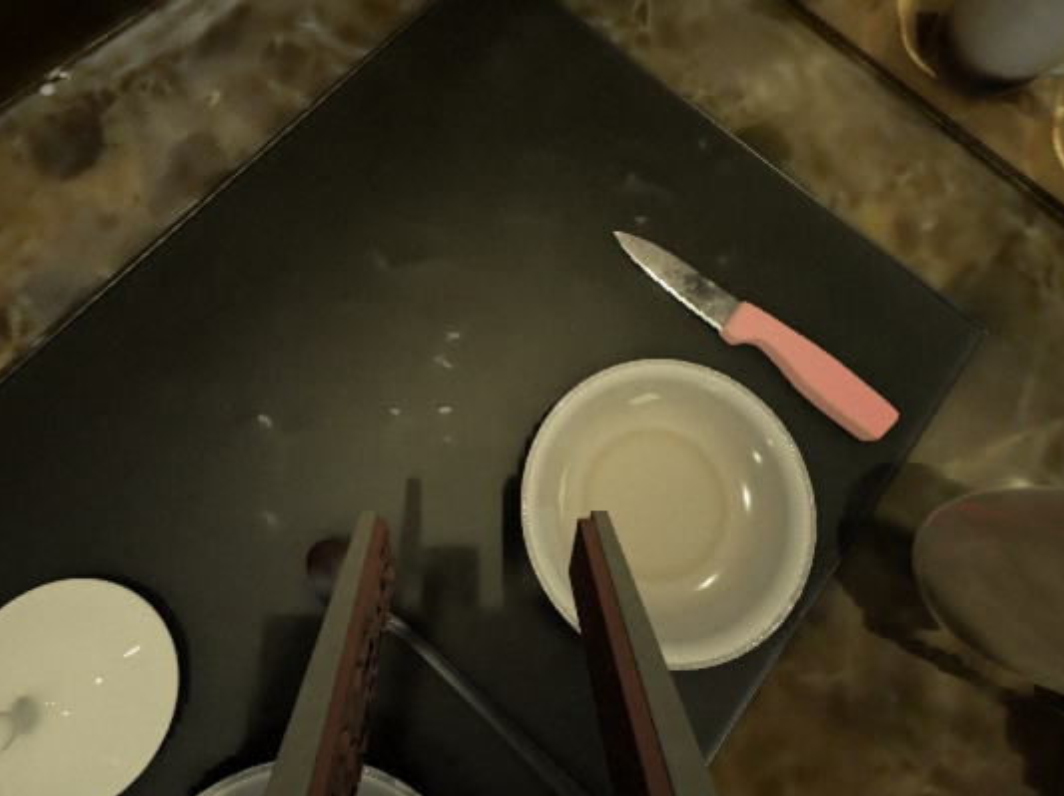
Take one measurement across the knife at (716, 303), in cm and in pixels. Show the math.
Actual span ≈ 18.3 cm
Endpoints: (618, 231), (888, 428)
Span in pixels = sqrt((888 - 618)^2 + (428 - 231)^2) = 334 px
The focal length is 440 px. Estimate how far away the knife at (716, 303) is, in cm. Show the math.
Distance = focal length * actual span / span in pixels = 440 * 18.3 / 334 = 24.1 cm
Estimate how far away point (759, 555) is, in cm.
22.4
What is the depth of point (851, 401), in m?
0.24
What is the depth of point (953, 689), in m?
0.23
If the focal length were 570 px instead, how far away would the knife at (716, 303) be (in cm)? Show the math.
Distance = focal length * actual span / span in pixels = 570 * 18.3 / 334 = 31.2 cm
